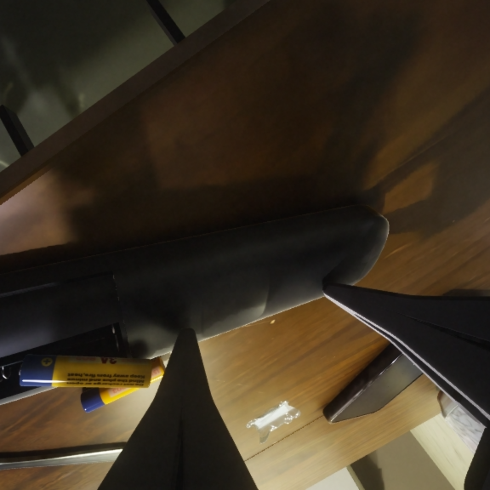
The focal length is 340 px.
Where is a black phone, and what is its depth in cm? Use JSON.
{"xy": [367, 395], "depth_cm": 31.6}
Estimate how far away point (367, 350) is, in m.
0.275
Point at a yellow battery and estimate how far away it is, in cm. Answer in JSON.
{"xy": [123, 373], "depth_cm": 11.9}
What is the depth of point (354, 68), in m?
0.110
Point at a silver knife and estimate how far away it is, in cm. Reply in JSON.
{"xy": [76, 458], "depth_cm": 20.8}
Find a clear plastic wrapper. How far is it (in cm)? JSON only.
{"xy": [275, 420], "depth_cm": 30.2}
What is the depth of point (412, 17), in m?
0.105
